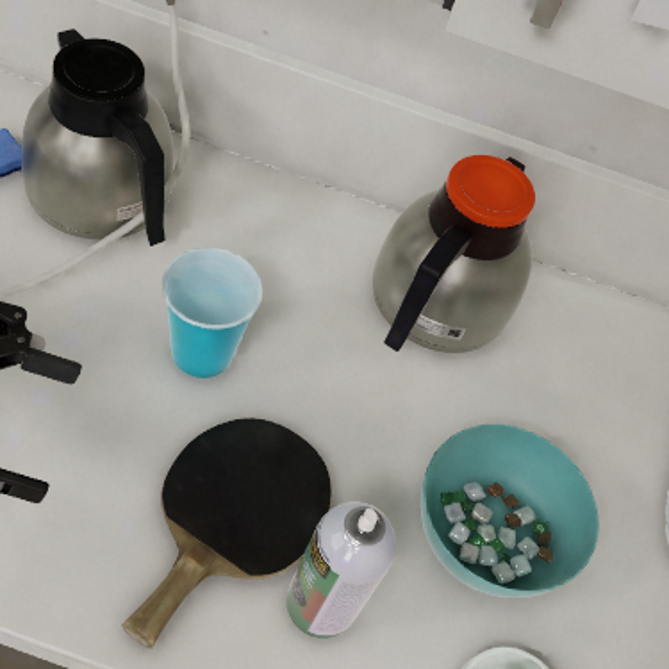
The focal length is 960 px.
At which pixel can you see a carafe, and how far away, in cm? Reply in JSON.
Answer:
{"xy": [486, 277], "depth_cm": 98.0}

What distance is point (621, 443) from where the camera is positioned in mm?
1039

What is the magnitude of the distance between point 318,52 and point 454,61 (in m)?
0.148

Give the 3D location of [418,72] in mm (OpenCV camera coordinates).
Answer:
(89, -279, 1028)

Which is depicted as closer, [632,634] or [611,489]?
[632,634]

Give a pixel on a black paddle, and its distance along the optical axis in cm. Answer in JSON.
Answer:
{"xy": [218, 514], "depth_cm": 88.0}

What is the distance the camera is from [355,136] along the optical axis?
109.6 cm

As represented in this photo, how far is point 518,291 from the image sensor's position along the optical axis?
1013 millimetres

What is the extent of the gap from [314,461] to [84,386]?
0.240m

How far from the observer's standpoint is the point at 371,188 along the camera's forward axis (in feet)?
3.775

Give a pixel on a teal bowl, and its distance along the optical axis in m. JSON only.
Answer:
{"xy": [575, 537], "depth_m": 0.923}

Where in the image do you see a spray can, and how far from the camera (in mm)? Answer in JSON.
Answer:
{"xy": [346, 539], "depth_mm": 722}

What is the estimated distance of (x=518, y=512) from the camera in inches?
37.36

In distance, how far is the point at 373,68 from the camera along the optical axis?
1040 millimetres

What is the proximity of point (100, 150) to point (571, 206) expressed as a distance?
51.9cm

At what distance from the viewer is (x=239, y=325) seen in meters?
0.897

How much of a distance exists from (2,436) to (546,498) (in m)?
0.533

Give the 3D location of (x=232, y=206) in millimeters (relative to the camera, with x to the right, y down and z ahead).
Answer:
(-119, -150, 1119)

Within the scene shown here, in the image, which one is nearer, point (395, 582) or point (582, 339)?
point (395, 582)

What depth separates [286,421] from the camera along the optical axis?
3.180 feet
